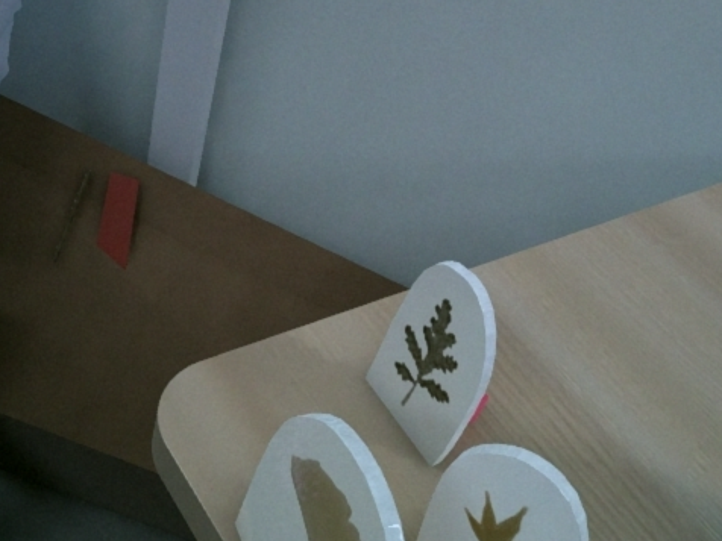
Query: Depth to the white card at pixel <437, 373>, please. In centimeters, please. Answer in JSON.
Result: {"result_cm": 36.4}
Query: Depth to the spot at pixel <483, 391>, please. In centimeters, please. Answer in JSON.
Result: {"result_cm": 34.9}
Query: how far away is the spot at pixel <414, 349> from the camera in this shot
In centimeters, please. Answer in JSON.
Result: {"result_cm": 37.3}
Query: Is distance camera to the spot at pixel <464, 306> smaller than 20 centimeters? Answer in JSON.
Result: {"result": false}
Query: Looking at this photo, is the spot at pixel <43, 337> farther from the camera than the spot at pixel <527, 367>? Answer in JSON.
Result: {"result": true}
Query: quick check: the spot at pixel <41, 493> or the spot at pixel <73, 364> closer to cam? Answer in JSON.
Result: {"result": "spot at pixel <73, 364>"}
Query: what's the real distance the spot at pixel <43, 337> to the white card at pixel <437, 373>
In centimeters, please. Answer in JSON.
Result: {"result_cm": 57.6}
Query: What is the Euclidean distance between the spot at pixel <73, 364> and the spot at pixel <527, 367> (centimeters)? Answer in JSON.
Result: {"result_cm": 53.0}
